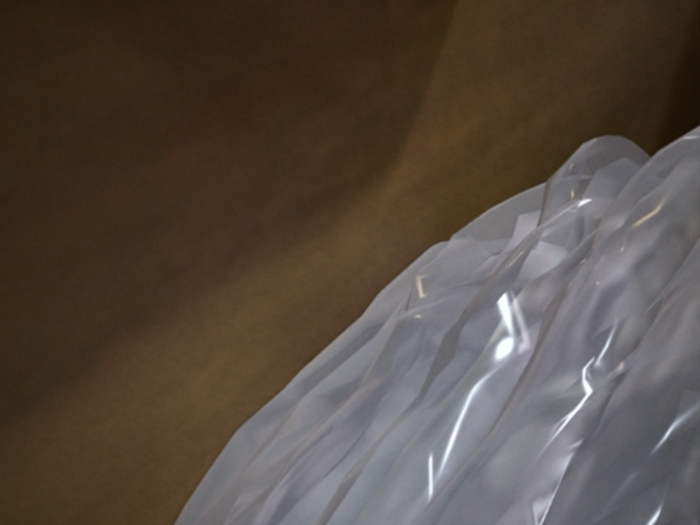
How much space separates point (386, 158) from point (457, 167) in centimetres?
1.7

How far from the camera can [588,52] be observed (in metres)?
0.23

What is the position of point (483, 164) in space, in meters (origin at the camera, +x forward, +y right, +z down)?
(0.223, 0.023, -0.017)

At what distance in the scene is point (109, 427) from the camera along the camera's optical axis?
18.4 centimetres

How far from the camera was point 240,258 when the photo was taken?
19.2 cm

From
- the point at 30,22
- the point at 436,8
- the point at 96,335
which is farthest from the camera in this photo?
the point at 436,8

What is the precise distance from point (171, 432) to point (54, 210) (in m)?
0.04

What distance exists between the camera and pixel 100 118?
0.17m

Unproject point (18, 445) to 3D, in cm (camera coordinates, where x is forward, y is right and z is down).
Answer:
(17.4, -4.5, 2.5)

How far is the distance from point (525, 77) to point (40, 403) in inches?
3.96

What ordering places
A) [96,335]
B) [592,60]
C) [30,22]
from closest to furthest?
[30,22]
[96,335]
[592,60]

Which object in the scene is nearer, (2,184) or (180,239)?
(2,184)

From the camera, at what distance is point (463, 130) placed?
0.712ft

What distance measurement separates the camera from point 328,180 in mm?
200

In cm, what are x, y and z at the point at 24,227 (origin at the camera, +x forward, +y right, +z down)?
(16.5, -4.2, -0.4)

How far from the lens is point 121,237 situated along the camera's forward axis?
176 millimetres

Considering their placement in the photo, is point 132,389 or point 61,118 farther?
point 132,389

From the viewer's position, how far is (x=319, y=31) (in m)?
0.19

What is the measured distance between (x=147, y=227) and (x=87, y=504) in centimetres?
4.2

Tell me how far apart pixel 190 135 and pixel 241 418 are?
4.8 cm

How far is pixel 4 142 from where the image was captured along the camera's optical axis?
0.16 meters

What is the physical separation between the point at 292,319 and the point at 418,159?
0.110ft
